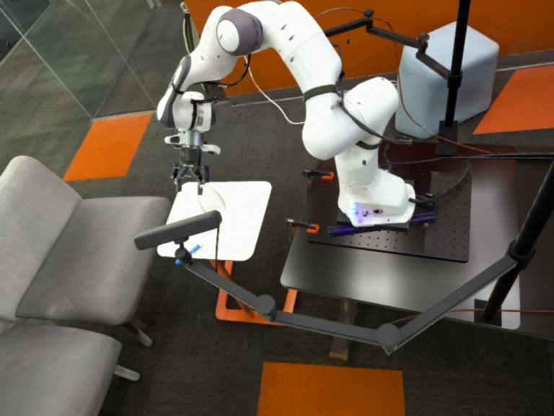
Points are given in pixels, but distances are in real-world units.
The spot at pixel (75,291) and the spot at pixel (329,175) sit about 1.24 m from each other.
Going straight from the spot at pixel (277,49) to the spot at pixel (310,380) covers 1.37 m.
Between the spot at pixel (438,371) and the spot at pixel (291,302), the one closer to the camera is the spot at pixel (438,371).
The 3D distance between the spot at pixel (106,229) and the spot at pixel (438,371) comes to 1.62 m.
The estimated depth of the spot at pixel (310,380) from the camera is 1.67 m.
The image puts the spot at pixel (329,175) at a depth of 1.30 m.
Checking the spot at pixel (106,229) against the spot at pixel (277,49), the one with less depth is the spot at pixel (277,49).
